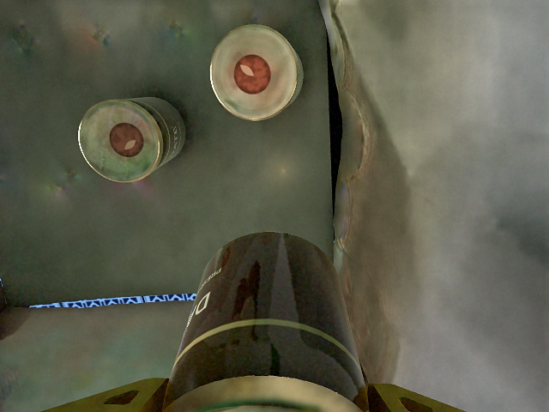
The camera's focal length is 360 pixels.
Operator: Would moving the gripper 4 inches in its pointing direction leave it still before the jar at column 123, row 142? Yes or no?
Robot: Yes.
Operator: Which way should I jog the tool to line it up with the jar at column 123, row 142, left or right? Answer in a sentence.
Robot: Relative to the gripper, the jar at column 123, row 142 is on the left.
Operator: For the jar at column 123, row 142, give the up-or-down offset from the gripper's boresight in the wrist image. In inches, please. Answer in a sentence.
Robot: In the tool frame, the jar at column 123, row 142's up/down displacement from the approach line is 1.6 inches up.
